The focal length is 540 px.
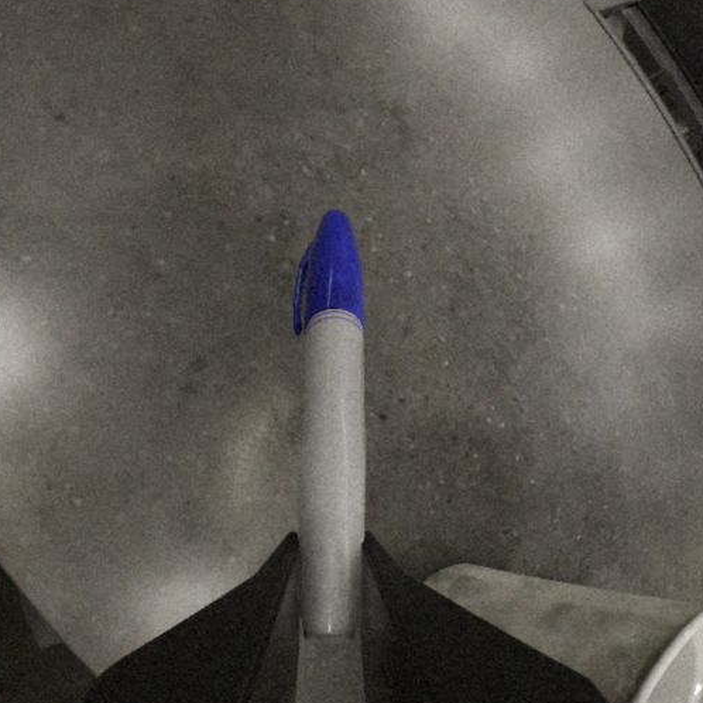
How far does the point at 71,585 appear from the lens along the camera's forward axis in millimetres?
186

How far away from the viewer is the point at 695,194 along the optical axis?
396mm

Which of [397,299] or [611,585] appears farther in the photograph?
[611,585]

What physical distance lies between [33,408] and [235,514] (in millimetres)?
96

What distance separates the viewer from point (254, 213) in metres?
0.239

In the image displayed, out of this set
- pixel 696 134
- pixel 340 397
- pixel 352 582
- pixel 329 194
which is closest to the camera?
pixel 352 582

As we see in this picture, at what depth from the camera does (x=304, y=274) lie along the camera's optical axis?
0.562 feet

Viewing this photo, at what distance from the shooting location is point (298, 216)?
24.7 cm

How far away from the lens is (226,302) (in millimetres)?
228

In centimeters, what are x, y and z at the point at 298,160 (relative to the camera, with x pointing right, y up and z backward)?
(-2.5, 9.3, -25.1)

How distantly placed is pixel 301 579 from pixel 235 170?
19.1cm

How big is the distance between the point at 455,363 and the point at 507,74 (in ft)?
0.673

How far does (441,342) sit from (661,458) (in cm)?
19.8

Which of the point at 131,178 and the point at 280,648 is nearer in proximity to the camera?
the point at 280,648

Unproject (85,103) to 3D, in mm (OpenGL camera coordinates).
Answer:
(-123, 117, -213)

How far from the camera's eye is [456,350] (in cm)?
27.1

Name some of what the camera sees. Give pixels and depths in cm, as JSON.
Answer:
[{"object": "marker", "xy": [340, 459], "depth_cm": 12.1}]

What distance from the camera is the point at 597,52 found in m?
0.372
